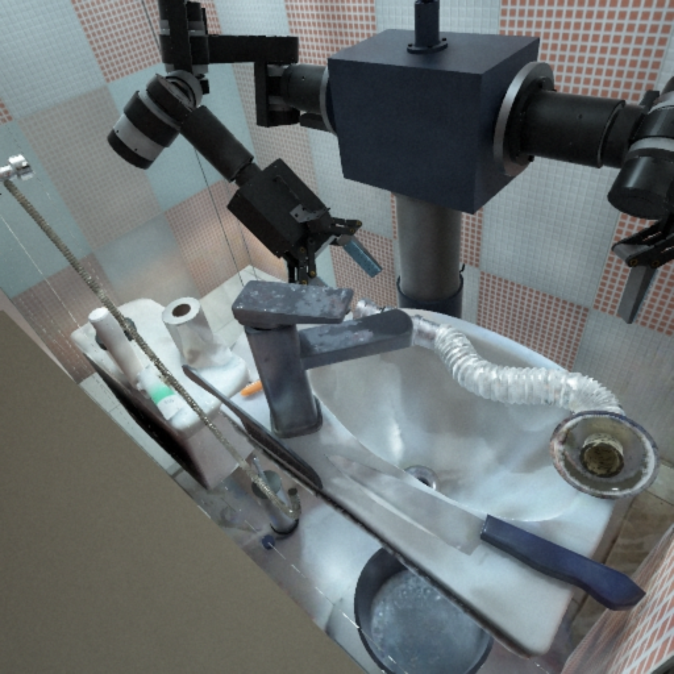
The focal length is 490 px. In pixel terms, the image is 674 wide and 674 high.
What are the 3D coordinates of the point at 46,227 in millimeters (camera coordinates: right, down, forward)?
(-484, -183, 808)

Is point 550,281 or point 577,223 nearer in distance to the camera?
point 577,223

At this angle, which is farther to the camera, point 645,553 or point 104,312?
point 645,553

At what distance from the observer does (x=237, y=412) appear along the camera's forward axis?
56.5 cm

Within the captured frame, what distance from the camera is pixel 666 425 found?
1.520 metres

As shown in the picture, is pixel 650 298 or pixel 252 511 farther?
pixel 252 511

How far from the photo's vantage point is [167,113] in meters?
0.595

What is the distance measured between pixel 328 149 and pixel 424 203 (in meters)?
0.984

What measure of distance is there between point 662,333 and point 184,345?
1.274 metres

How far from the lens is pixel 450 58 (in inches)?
29.75

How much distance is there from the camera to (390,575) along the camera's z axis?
139.5cm

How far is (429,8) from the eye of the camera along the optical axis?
75.6 centimetres

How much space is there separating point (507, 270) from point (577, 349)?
34.3cm

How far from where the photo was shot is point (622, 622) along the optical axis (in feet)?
1.557

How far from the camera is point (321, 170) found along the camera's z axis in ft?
6.211

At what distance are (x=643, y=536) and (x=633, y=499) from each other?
120 millimetres

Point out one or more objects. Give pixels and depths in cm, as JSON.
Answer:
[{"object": "toilet paper roll", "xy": [199, 336], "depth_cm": 112.9}, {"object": "flexible drain hose", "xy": [625, 467], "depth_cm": 47.4}, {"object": "dark grey tap", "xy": [290, 408], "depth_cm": 55.2}, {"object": "long white tube", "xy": [121, 349], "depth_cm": 104.0}, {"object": "kitchen knife", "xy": [565, 561], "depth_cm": 42.5}]

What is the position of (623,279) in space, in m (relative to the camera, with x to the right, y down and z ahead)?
(0.782, -0.156, 1.325)
